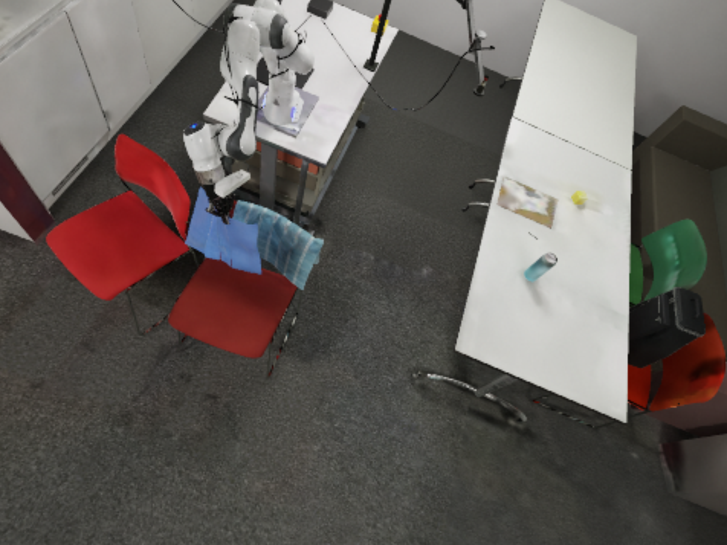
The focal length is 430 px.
(1) Tell me the distance between the camera and the blue cloth at 216,238. Answer in centimeters.
Solution: Its depth is about 168 centimetres.
(2) What distance separates the light blue striped towel at 300,251 from the camera? Answer in centimeters.
Solution: Around 180 centimetres.
(3) what depth is the black case at 649,325 at
Answer in centimeters.
Solution: About 199 centimetres from the camera.
